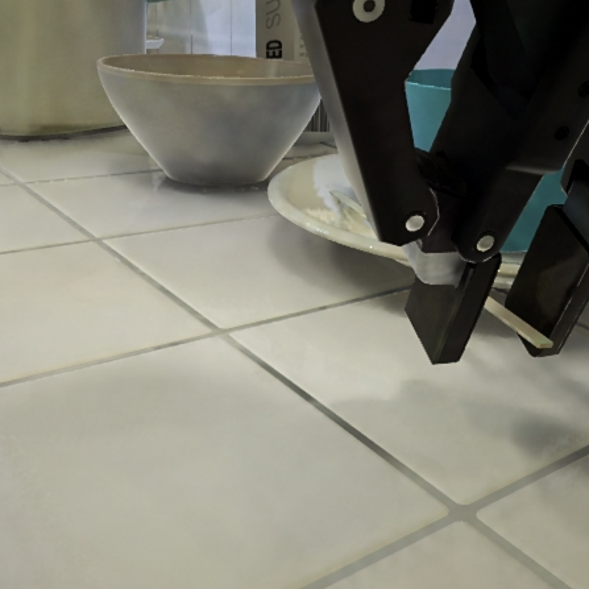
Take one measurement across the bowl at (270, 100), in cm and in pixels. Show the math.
True size ≈ 9.9 cm
Edge pixels: (122, 119), (309, 119)
Size in the image = 309 − 122 = 187 px
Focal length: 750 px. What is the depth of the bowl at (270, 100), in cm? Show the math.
Depth = focal length × true size / size in the image = 750 × 9.9 / 187 = 39.7 cm
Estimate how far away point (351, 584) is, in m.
0.144
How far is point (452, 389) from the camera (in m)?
0.219
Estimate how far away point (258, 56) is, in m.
0.538
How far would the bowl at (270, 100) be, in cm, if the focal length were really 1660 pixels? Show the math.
Depth = focal length × true size / size in the image = 1660 × 9.9 / 187 = 87.9 cm
